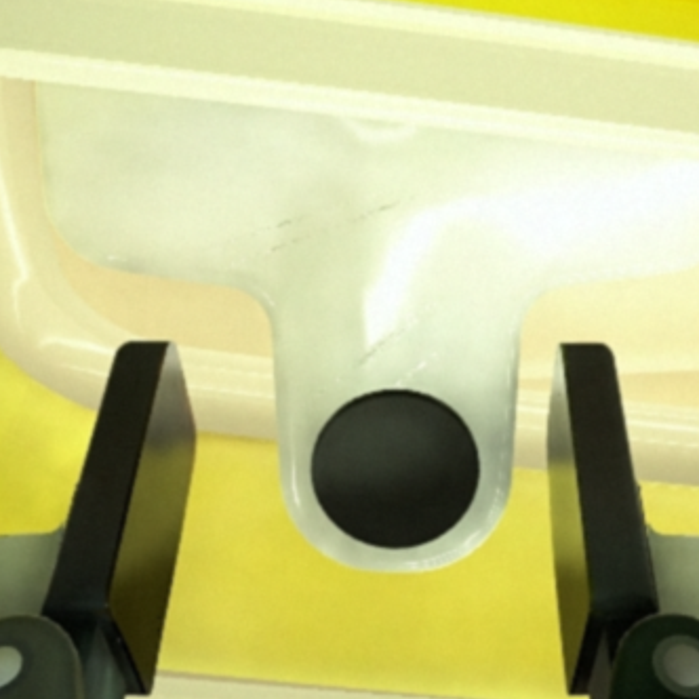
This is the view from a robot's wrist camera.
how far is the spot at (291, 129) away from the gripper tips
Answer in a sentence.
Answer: The gap from the gripper tips to the spot at (291, 129) is around 0.035 m.
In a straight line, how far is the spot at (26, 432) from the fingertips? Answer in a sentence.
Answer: Measured at the fingertips, my distance to the spot at (26, 432) is 0.068 m.
